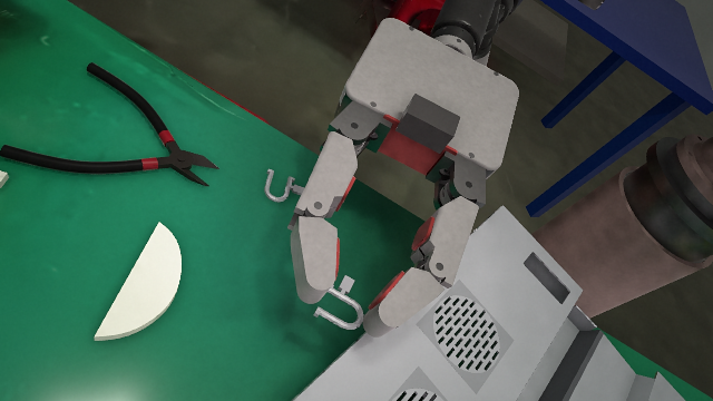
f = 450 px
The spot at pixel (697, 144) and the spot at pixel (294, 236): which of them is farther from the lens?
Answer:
spot at pixel (697, 144)
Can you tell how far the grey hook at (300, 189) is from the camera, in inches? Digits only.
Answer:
17.1
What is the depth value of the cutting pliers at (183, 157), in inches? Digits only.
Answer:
15.6
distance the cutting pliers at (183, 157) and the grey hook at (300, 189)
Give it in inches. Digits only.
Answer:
4.3
